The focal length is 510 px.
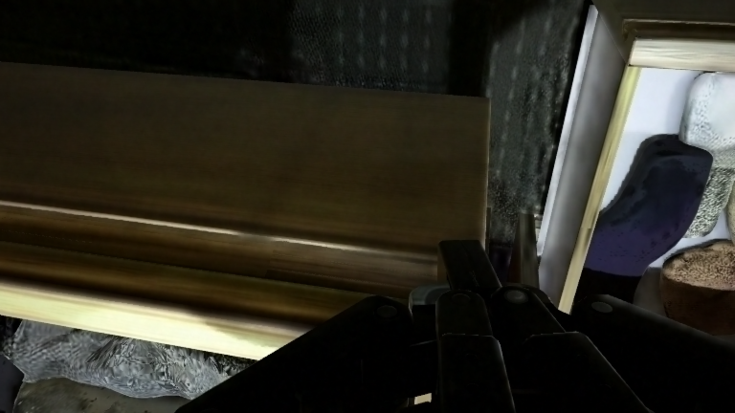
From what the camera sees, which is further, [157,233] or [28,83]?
[28,83]

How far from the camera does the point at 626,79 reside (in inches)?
14.83

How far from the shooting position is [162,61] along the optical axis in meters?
0.671

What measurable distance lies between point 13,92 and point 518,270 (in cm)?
52.3

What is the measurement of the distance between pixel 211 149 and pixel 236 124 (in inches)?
1.17

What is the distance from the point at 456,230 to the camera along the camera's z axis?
20.2cm

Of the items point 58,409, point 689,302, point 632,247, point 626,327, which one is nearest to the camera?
point 626,327

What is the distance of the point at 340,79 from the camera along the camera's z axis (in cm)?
63.3

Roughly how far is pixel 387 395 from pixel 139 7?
656 mm

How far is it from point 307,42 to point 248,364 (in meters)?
0.408

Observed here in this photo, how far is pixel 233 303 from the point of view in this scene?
0.170m

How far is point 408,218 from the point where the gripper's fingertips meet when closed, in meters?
0.042

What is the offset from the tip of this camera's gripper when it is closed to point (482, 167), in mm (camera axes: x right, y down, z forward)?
(25, -37, 71)

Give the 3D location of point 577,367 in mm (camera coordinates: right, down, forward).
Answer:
(38, 29, 93)

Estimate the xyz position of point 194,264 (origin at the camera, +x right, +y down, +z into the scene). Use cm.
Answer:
(-6.7, 2.2, 19.9)

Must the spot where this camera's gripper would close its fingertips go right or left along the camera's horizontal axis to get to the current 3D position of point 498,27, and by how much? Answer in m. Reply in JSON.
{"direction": "right", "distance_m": 0.112}

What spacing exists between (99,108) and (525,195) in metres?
0.518

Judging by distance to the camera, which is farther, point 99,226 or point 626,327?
point 99,226

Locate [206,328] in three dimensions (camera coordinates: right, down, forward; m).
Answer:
(-0.053, 0.040, 0.170)

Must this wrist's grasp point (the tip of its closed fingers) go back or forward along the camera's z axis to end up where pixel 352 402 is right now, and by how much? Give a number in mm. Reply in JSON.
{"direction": "back", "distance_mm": 48}

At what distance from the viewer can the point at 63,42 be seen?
68.6 cm

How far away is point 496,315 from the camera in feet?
0.401

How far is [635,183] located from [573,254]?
0.128m

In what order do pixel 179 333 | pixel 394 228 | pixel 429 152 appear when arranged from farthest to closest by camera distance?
pixel 429 152 → pixel 394 228 → pixel 179 333

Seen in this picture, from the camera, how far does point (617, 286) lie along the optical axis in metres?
0.631

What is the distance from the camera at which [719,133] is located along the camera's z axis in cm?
49.8

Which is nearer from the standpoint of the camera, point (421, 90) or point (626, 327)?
point (626, 327)
